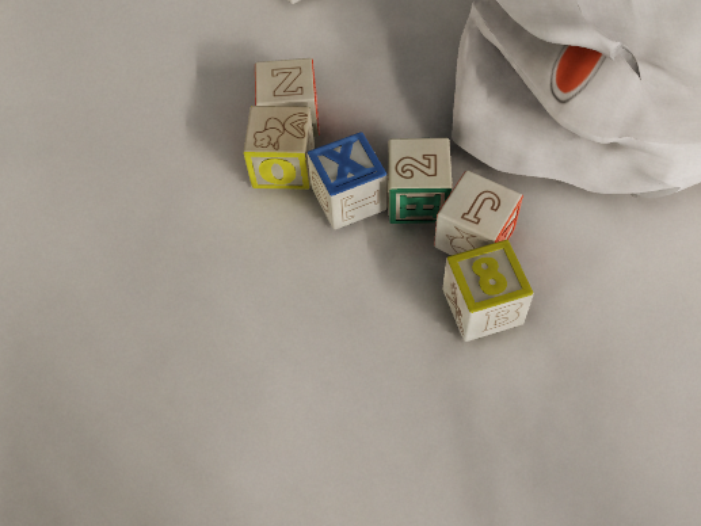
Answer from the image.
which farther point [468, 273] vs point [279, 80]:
point [279, 80]
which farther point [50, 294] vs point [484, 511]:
point [50, 294]
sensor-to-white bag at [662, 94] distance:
363 mm
